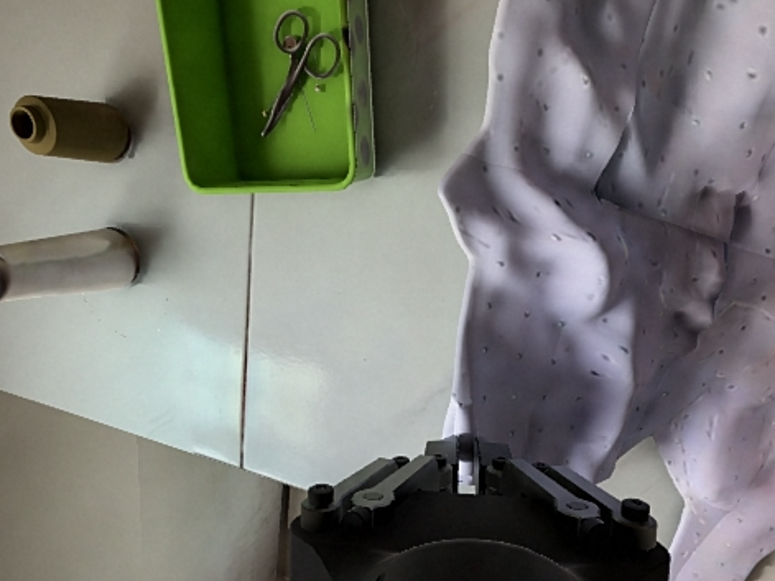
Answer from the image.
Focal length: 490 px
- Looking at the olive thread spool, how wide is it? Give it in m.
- roughly 0.04 m
